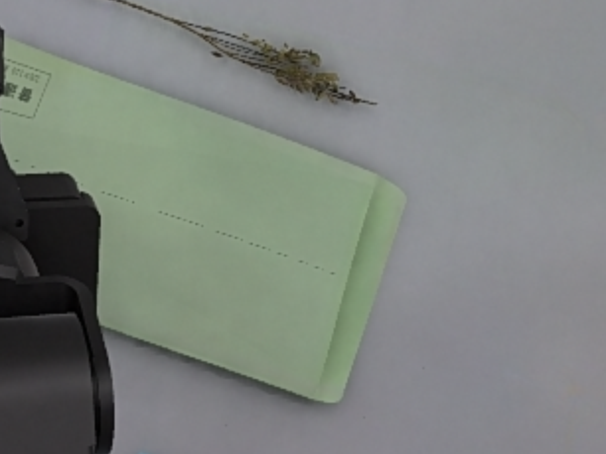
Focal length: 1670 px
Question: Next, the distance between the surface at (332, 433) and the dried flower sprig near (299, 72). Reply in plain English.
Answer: The surface at (332, 433) and the dried flower sprig near (299, 72) sit about 16.8 cm from each other.

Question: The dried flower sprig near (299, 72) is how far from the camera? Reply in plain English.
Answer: The dried flower sprig near (299, 72) has a depth from the camera of 78.0 cm.

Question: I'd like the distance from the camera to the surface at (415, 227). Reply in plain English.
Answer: The distance between the camera and the surface at (415, 227) comes out to 79.0 cm.

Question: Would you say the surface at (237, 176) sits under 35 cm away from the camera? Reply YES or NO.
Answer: NO.

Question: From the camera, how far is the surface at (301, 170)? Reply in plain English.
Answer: The surface at (301, 170) sits 76.9 cm from the camera.

